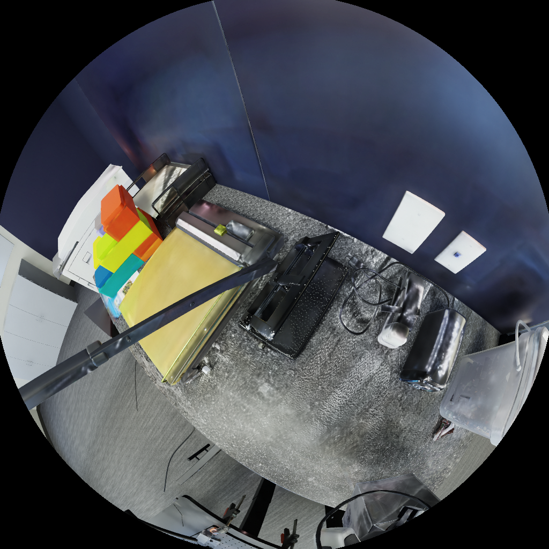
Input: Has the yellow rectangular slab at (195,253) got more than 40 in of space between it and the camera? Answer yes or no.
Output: No.
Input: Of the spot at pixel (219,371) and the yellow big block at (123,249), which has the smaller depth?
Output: Going with the spot at pixel (219,371).
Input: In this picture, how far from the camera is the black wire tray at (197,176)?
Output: I'd estimate 21.4 in.
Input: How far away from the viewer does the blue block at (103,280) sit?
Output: It's roughly 18.0 in from the lens.
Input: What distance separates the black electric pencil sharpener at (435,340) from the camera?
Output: Approximately 10.1 in.
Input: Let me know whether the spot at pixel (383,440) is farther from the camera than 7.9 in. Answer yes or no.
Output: Yes.
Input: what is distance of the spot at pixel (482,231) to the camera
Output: I'd estimate 7.5 in.
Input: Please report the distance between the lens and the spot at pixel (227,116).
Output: Its depth is about 12.9 in.
